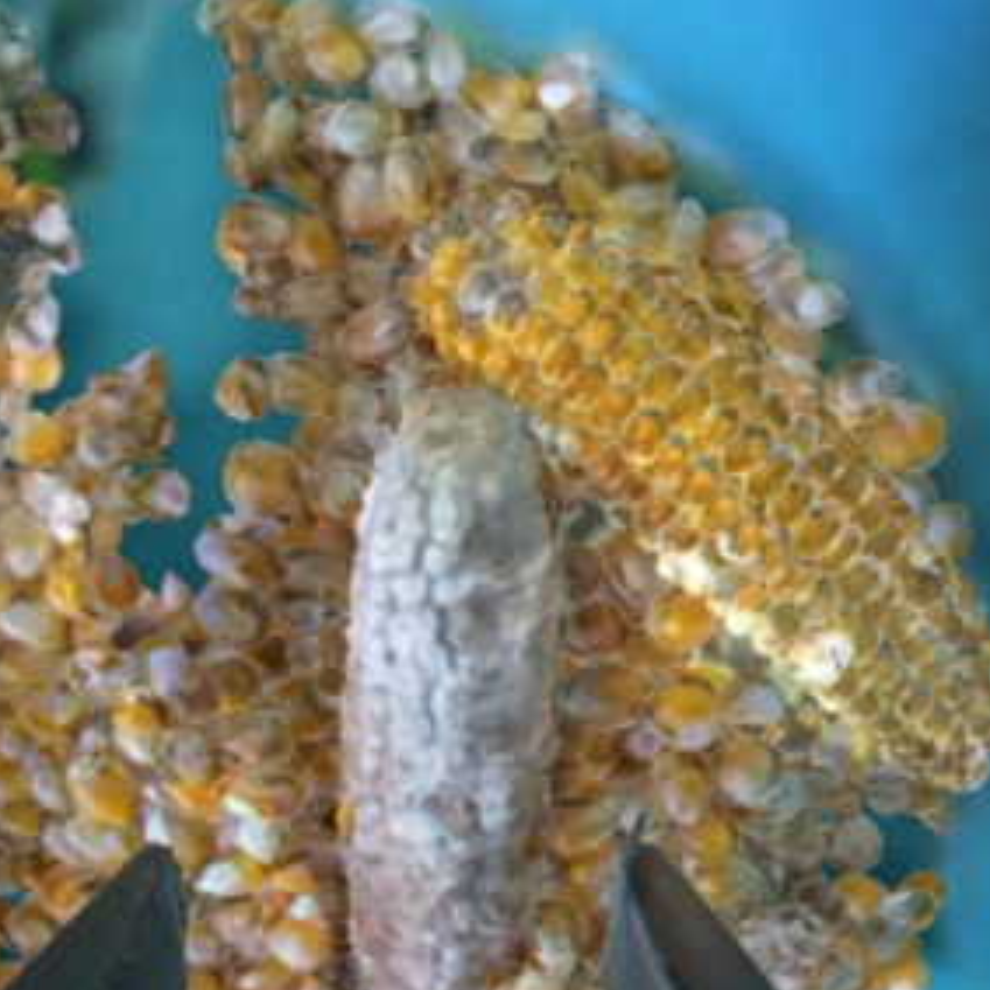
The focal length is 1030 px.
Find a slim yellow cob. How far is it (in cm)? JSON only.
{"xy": [624, 330], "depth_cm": 11.5}
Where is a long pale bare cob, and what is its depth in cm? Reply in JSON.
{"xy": [449, 701], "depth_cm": 11.4}
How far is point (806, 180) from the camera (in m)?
0.127
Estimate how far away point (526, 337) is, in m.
0.115
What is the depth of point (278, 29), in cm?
14.6
